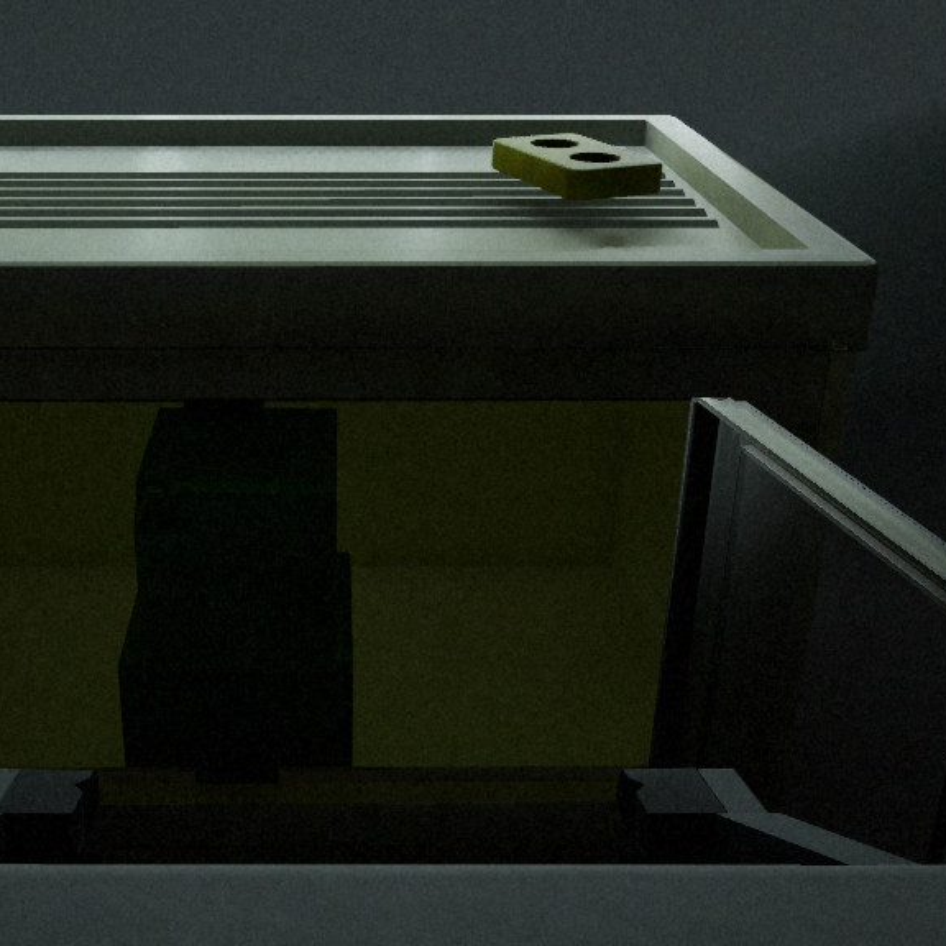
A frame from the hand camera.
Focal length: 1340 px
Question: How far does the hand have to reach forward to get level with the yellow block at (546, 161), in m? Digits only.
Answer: 0.167

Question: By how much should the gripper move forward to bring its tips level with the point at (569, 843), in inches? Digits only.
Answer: 5.6

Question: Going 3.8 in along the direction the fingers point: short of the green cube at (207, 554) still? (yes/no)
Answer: yes

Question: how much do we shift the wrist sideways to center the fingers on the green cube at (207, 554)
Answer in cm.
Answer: 3.4 to the left

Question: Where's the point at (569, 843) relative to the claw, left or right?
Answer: right

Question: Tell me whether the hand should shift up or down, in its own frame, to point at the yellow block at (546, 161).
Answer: up

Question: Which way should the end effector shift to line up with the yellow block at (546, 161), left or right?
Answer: right

